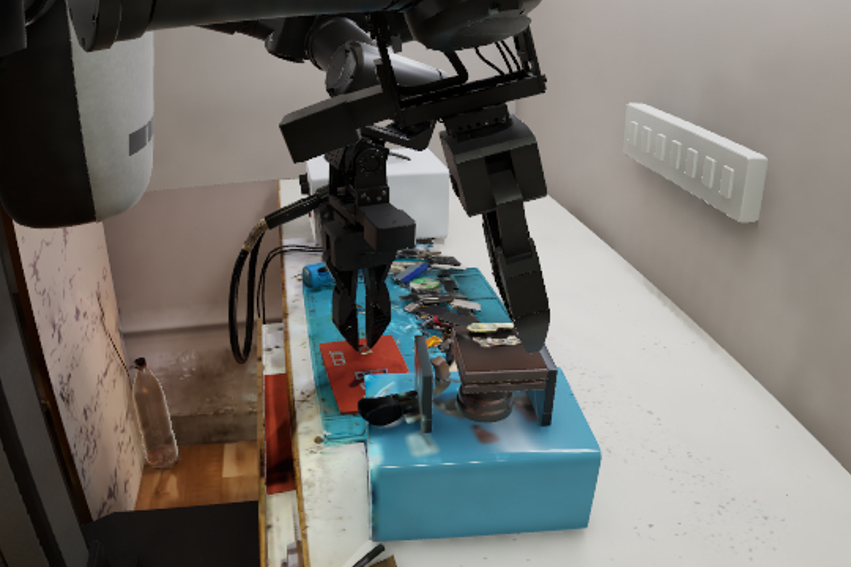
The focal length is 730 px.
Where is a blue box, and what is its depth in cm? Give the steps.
Pixel: (475, 432)
Edge pixels: (367, 438), (587, 422)
Apparent size = sqrt((587 - 367)**2 + (438 - 422)**2) = 221 px
True size ~ 20.9 cm
Distance from the camera = focal length * true size / apparent size = 730 * 20.9 / 221 = 69.0 cm
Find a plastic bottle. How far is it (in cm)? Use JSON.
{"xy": [142, 396], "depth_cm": 185.6}
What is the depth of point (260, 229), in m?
1.23
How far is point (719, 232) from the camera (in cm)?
95.1
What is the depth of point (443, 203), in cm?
129.3
